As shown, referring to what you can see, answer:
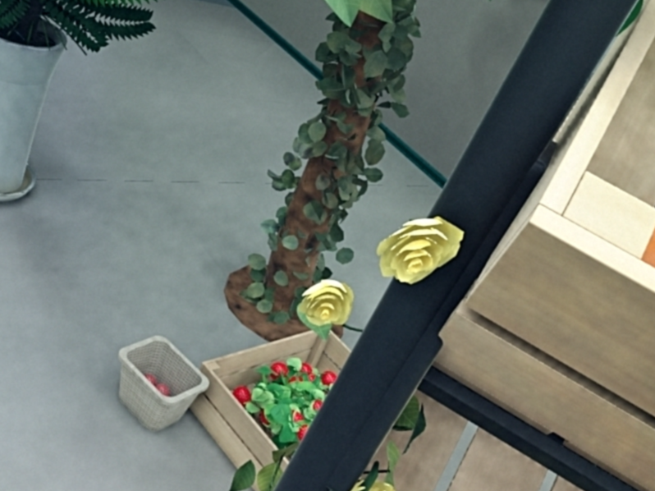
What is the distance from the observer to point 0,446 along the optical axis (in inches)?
61.93

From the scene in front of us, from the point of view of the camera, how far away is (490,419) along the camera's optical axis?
1.153 ft

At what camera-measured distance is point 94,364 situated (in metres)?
1.872

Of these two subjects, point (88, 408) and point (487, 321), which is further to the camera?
point (88, 408)

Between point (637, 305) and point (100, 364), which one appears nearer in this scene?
point (637, 305)

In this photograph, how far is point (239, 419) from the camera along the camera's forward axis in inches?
68.96

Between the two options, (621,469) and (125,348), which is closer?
(621,469)

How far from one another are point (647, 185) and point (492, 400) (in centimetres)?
15.3

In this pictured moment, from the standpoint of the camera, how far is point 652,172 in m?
0.424

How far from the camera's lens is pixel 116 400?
1805 millimetres

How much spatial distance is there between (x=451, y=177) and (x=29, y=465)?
4.933 feet

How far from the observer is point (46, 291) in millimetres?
2023

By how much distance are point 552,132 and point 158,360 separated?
168.2 centimetres

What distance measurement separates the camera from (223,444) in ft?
5.910

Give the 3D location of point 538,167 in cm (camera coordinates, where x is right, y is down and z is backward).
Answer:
(7.9, -2.9, -29.2)

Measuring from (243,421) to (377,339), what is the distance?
146.5cm

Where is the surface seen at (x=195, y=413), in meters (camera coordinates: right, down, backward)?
(-0.322, 0.410, -1.863)

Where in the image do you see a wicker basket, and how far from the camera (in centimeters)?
(153, 358), 185.6 centimeters
